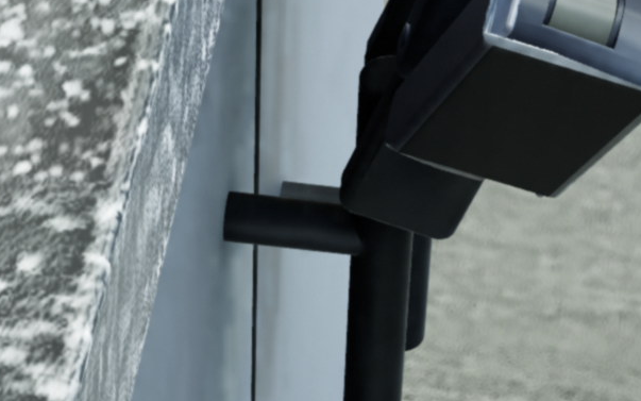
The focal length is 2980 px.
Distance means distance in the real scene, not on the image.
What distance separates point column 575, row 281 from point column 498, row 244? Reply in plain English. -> About 4.5 cm, straight-line.
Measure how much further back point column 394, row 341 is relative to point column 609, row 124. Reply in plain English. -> 12.2 cm.
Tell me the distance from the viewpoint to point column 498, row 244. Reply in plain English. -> Close to 151.4 cm.
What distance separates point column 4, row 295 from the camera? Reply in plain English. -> Around 31.4 cm.
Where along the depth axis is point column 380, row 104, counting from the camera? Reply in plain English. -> Its depth is about 51.7 cm.
